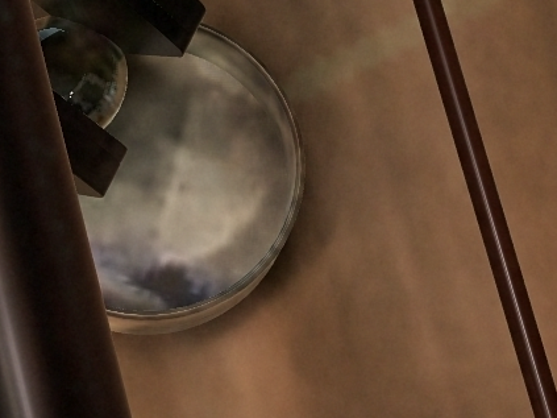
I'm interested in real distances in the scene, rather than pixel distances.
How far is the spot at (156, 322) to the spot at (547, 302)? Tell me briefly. Somewhere around 2.3 inches.
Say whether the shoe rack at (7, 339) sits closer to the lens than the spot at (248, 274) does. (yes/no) yes
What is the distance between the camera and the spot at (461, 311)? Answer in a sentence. The spot at (461, 311) sits about 12.3 inches away.
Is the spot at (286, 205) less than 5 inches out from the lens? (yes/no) no
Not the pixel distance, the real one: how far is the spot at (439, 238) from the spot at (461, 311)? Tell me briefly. 0.4 inches or so.
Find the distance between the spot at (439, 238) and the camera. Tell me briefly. Looks like 12.4 inches.
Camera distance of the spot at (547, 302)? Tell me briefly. Looks like 12.3 inches.
